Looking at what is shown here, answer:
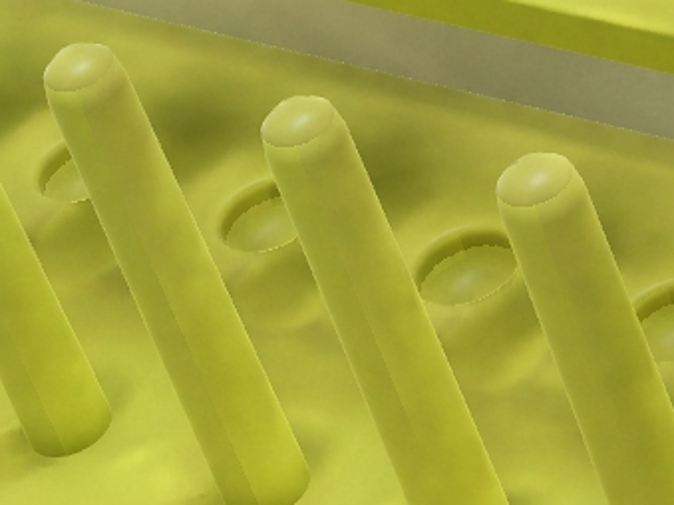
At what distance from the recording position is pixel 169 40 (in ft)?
2.106

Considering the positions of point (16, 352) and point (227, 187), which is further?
point (227, 187)

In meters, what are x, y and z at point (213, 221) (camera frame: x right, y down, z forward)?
(-0.015, -0.004, 0.610)

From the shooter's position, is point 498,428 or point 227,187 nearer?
point 498,428

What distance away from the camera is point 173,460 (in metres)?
0.578

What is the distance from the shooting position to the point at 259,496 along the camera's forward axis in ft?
1.846

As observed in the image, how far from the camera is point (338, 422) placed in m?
0.573

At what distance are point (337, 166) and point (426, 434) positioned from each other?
3.7cm

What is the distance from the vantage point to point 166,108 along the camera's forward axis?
63.1 cm

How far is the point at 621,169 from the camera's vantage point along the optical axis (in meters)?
0.592

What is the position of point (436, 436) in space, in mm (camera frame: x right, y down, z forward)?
(11, 20, 532)

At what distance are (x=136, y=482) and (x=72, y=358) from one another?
0.054ft

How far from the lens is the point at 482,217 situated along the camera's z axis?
23.38 inches

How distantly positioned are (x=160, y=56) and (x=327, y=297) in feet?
0.407

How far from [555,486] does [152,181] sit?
0.059m

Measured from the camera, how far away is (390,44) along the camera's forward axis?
0.648m

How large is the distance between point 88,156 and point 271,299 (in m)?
0.067

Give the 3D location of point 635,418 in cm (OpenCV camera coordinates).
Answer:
(3.1, 1.7, 50.5)

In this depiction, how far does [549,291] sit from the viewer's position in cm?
49.4

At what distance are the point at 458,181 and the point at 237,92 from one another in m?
0.041
